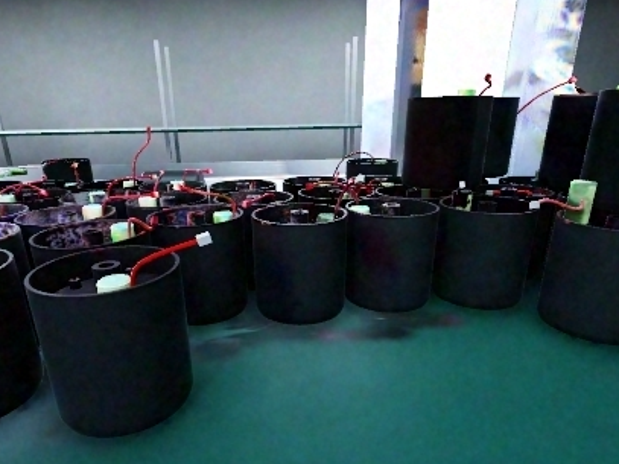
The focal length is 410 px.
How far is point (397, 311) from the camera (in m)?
0.334
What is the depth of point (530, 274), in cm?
39.0
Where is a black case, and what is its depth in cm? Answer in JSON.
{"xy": [434, 143], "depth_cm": 36.8}
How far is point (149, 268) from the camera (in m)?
0.253
